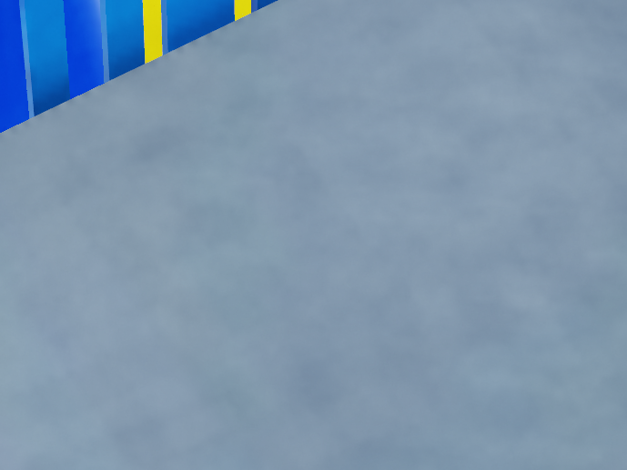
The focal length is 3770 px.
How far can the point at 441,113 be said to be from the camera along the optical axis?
2.914ft

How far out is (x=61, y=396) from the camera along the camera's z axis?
0.846m

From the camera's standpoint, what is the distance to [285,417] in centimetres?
84.4

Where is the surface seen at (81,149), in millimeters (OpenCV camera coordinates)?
(-54, -20, 881)

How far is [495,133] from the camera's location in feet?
2.905

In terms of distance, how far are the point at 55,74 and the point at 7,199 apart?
6.7cm

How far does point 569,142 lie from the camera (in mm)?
884

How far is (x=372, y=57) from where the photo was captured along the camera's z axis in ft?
2.942

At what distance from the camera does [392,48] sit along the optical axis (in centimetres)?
89.8

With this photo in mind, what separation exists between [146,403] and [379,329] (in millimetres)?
56

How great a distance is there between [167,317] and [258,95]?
0.065 meters

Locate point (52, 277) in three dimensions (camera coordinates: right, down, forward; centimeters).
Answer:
(-6.0, 1.0, 86.2)

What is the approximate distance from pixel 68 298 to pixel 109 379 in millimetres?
23

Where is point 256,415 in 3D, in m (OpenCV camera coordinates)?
(-0.013, 0.040, 0.844)

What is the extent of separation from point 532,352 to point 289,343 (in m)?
0.055

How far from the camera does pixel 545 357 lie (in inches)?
33.58

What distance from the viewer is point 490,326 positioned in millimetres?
857

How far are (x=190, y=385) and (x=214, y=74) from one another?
0.085 metres
